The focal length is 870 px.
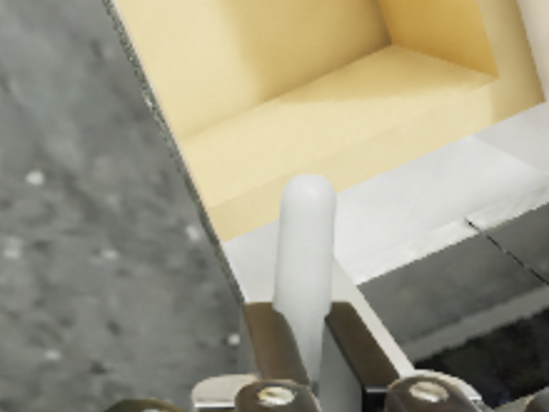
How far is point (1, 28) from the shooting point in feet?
0.561

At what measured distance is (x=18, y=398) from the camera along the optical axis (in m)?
0.193

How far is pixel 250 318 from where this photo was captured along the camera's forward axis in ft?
0.524

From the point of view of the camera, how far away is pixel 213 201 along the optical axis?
26.9 cm

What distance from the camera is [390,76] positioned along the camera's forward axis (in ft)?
1.057
